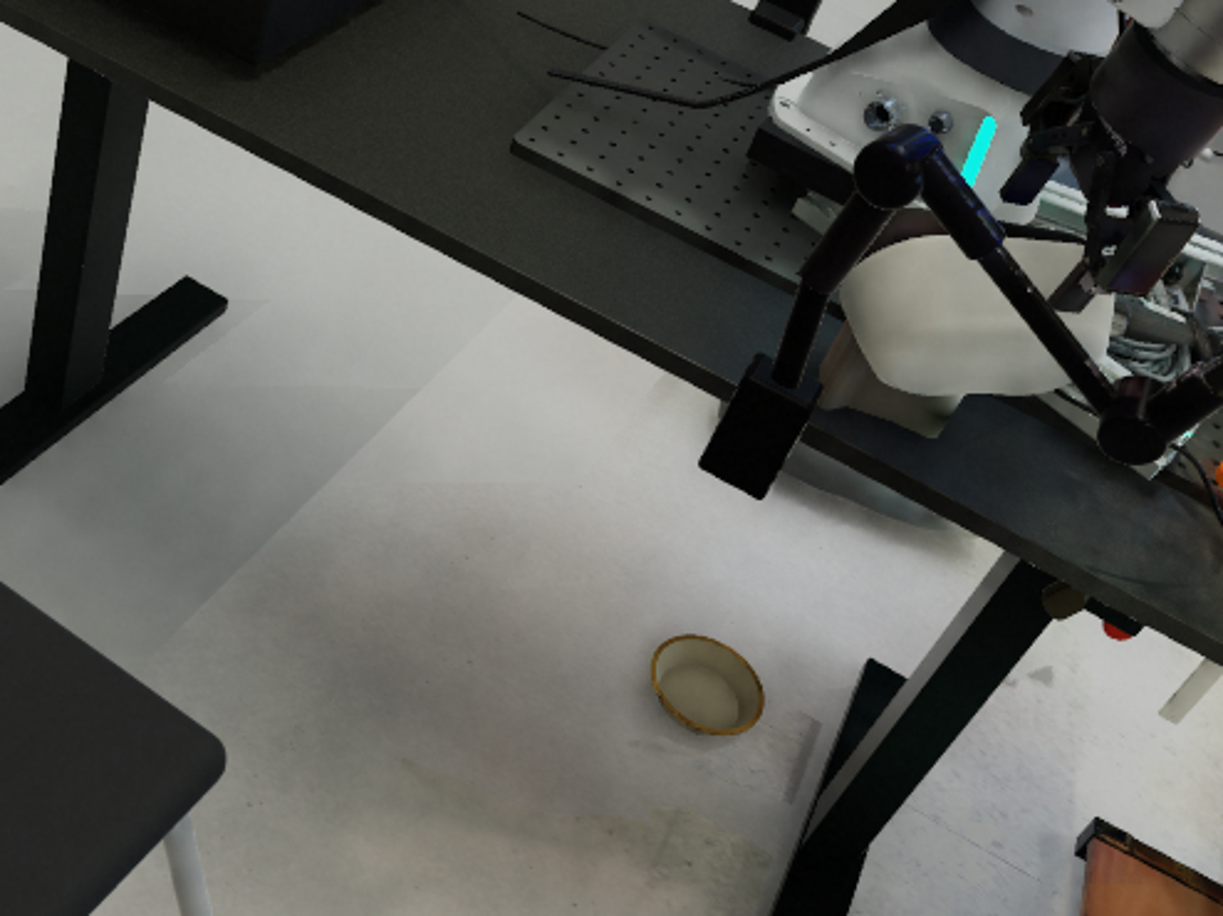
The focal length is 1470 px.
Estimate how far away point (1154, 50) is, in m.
0.788
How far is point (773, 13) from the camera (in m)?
1.462
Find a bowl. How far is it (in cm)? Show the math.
Pixel: (706, 667)
Opposite edges: (653, 684), (761, 684)
Size in pixels = 761 - 653 = 108 px
Actual size ≈ 12.6 cm
Depth = focal length · actual size / size in pixels = 1470 · 12.6 / 108 = 171.5 cm
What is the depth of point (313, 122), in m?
1.085
